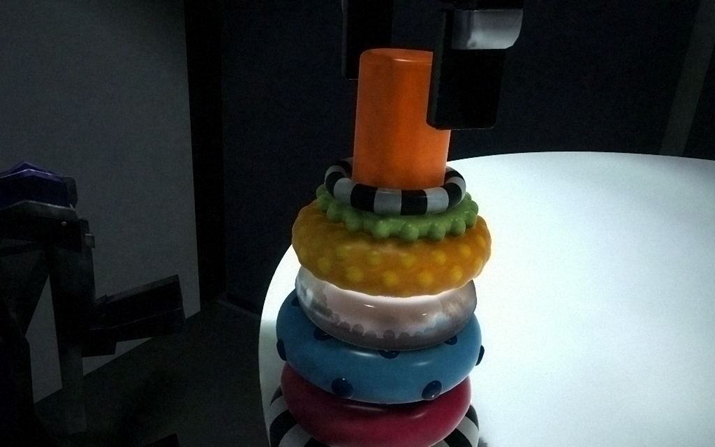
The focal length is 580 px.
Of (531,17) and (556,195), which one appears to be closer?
(556,195)

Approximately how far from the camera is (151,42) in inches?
69.74

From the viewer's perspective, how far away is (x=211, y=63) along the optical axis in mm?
2035

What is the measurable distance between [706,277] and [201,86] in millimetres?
1825

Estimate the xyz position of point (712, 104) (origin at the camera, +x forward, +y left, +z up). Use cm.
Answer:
(122.3, -74.5, 25.0)

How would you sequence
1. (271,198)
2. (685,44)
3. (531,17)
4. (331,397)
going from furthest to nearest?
(271,198)
(531,17)
(685,44)
(331,397)

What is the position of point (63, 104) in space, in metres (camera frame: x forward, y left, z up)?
(1.588, 0.800, 0.324)

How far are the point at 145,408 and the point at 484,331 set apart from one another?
5.307 ft

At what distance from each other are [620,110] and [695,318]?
101.6cm

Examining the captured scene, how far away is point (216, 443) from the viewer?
1.641m

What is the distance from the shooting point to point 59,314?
0.494m

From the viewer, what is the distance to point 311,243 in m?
0.233

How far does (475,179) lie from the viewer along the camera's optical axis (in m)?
0.704

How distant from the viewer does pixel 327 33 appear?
5.509ft

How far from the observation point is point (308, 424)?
25.4 cm

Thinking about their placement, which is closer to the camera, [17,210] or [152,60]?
[17,210]

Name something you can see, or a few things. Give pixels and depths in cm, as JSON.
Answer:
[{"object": "light green ring", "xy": [376, 223], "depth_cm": 22.0}, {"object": "striped ring", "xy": [438, 202], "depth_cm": 22.4}]

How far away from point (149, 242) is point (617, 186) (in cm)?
162.6
